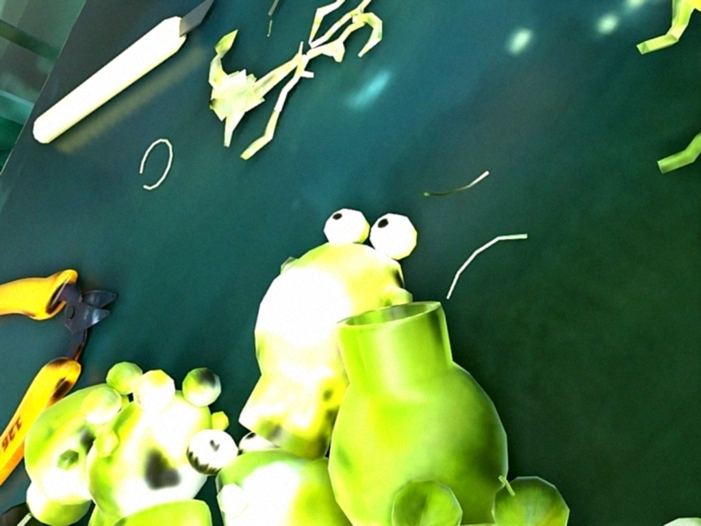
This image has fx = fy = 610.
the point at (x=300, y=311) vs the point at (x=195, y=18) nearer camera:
The point at (x=300, y=311).
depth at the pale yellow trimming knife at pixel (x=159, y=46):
239 millimeters.
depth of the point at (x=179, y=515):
122 millimeters.
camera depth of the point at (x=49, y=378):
233 millimeters.
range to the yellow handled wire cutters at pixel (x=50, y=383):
232 millimeters.
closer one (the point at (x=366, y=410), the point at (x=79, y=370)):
The point at (x=366, y=410).
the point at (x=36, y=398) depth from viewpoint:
236 millimeters.
